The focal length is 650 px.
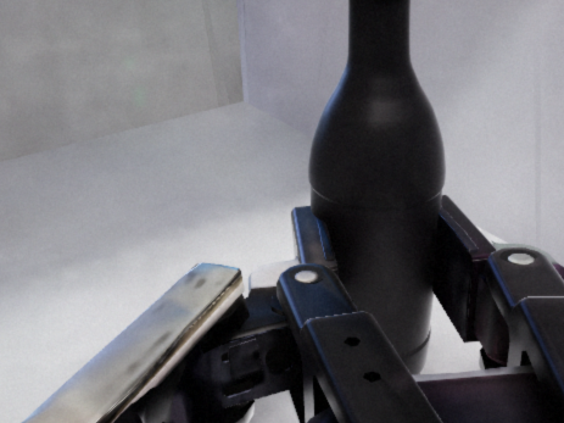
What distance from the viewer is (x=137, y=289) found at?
8.92 inches

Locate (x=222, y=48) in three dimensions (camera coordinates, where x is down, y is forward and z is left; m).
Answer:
(-0.091, 0.371, 0.034)

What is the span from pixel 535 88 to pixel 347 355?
15.7cm

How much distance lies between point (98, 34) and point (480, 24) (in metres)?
0.192

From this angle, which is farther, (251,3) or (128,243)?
(251,3)

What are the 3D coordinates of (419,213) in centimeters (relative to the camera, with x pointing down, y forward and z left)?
(0.1, 14.8, -3.1)

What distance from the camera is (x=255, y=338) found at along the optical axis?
117 millimetres

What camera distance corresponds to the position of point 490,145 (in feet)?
0.784

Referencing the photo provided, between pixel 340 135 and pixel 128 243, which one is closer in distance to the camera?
pixel 340 135

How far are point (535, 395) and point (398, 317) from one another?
6.8 cm

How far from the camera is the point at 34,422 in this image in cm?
8.2

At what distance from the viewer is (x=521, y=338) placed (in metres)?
0.102

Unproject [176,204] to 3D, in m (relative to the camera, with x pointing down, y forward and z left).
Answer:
(-0.003, 0.281, 0.046)

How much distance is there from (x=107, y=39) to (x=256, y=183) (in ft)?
0.372

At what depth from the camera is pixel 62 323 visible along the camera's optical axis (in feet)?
0.692

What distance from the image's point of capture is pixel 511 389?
0.093 metres

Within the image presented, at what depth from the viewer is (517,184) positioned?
23.3 cm

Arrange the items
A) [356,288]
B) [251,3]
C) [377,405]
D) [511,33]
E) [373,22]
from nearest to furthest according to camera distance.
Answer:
[377,405]
[373,22]
[356,288]
[511,33]
[251,3]

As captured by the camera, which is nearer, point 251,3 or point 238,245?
point 238,245

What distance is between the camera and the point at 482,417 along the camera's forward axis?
0.087 meters

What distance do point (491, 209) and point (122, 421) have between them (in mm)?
192

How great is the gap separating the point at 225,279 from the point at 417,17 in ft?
0.565

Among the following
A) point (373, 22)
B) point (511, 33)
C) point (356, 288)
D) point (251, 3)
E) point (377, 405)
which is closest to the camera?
point (377, 405)
